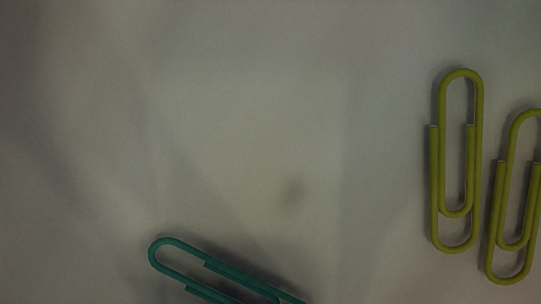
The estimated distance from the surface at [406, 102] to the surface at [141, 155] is 4 centimetres.
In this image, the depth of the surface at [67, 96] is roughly 10 centimetres.
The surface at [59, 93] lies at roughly 10 centimetres from the camera.
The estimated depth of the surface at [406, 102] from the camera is 10 centimetres.
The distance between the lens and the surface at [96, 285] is 11 centimetres.
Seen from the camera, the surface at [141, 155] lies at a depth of 10 centimetres.
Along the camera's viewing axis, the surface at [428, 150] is 10 centimetres out.
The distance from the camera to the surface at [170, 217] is 10 centimetres.
